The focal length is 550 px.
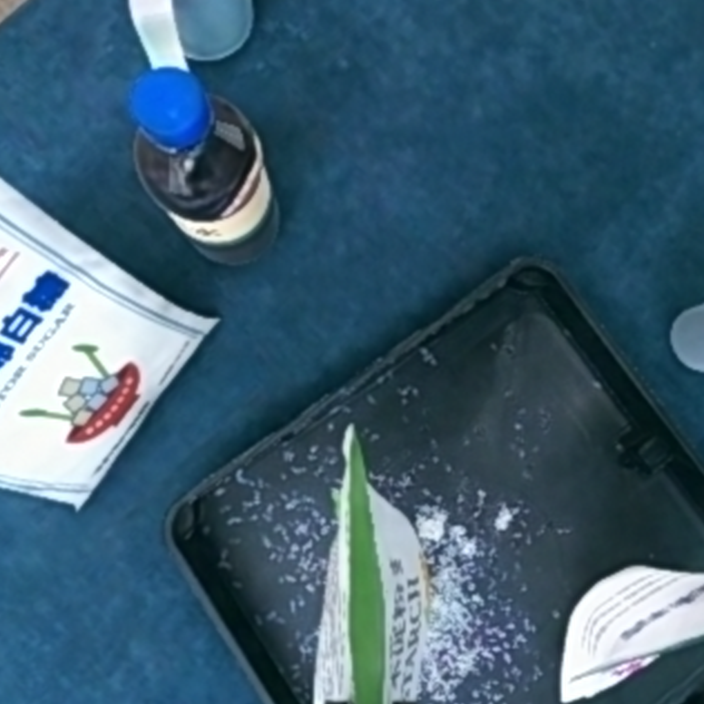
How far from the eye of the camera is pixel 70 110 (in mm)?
370

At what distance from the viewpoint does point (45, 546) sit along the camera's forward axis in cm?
34.4

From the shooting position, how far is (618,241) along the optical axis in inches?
14.68

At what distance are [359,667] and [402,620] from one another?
0.292 feet

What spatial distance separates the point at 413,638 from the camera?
0.677ft

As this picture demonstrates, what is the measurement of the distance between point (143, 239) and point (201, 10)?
14.5 cm

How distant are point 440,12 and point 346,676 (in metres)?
0.408

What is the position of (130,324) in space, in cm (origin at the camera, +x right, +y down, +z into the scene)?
(-11.7, -1.7, 28.7)

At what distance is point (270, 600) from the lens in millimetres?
339

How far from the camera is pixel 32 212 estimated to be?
232mm

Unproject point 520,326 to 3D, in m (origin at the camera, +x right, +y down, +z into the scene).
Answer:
(0.107, -0.020, 0.359)

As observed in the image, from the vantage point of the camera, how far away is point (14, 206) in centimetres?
22.6

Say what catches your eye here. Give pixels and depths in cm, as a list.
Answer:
- dark bottle (237,212): 27.7 cm

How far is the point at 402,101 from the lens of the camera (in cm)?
37.8
